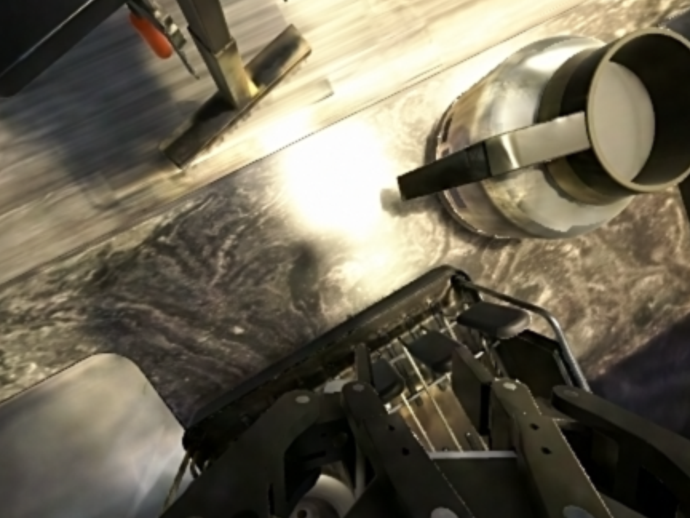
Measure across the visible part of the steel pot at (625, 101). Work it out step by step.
Physical span ≈ 15.2 cm
Opposite edges: (511, 55), (605, 223)
Span in pixels = √((605 − 511)² + (223 − 55)²) = 193 px
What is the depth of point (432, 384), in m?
0.307
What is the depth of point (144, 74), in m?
1.045
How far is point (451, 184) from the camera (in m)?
0.231
